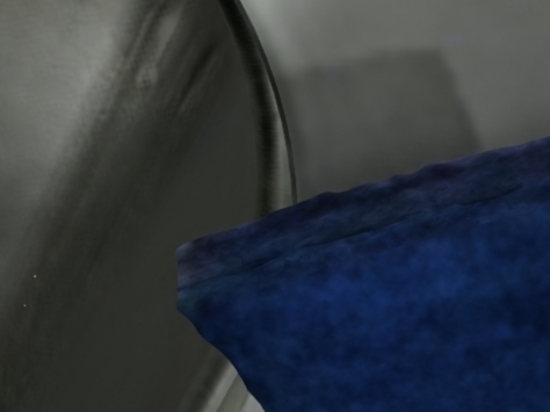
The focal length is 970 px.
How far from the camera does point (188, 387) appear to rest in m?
0.227

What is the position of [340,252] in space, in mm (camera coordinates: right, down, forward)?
(9, 6, 130)

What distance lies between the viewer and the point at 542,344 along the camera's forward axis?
0.437 feet

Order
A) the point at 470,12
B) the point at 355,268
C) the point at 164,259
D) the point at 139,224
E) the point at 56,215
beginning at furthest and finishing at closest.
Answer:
1. the point at 56,215
2. the point at 139,224
3. the point at 164,259
4. the point at 470,12
5. the point at 355,268

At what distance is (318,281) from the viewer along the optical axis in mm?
129

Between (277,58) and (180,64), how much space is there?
0.786 ft

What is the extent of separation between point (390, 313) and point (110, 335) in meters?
0.251

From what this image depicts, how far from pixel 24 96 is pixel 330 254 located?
318 millimetres

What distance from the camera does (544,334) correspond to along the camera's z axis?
0.434 feet

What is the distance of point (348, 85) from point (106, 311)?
25.7cm

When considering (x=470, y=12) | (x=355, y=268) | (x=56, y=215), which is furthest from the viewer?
(x=56, y=215)

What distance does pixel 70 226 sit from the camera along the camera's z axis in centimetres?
44.1

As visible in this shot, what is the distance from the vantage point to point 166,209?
1.220ft

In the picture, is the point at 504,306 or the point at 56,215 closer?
the point at 504,306

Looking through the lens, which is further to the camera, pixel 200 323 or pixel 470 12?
pixel 470 12

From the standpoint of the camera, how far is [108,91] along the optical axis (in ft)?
1.369

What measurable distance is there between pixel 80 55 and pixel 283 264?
0.301 m

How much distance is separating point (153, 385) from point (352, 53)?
13.4cm

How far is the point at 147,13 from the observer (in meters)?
0.402

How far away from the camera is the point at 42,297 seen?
455 mm

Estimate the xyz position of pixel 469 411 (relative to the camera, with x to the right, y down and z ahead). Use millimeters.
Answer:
(28, 30, 138)

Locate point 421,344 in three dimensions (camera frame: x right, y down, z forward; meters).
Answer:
(0.020, 0.019, 0.133)

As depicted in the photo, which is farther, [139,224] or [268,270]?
[139,224]
